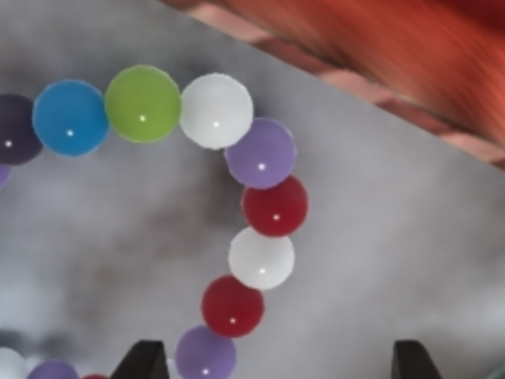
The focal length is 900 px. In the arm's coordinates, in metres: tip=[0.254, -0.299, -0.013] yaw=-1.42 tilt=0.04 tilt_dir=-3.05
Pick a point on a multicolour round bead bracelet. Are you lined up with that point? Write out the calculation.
Multicolour round bead bracelet: pixel (213, 100)
Where the gripper would land: (285, 235)
Error right in the picture ≈ -0.009 m
Error up in the picture ≈ 0.024 m
Picture right, in the arm's axes = (cos(yaw), sin(yaw)) = (cos(-1.42), sin(-1.42)) = (0.150, -0.989)
Picture up, in the arm's axes = (-sin(yaw), cos(yaw)) = (0.989, 0.150)
Move = error right × picture right + error up × picture up = -0.009 × (0.150, -0.989) + 0.024 × (0.989, 0.150) = (0.022, 0.013) m
Target = tip + move = (0.254, -0.299) + (0.022, 0.013) = (0.276, -0.286) m
Length of the move = √(0.022² + 0.013²) = 0.026 m
Lined up (within 0.02 m)? 0.026 ≥ 0.02, so no
